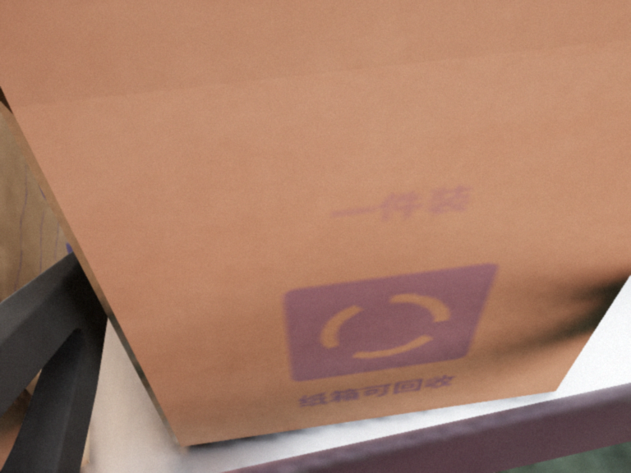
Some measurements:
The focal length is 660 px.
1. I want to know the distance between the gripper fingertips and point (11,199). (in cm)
7 cm.
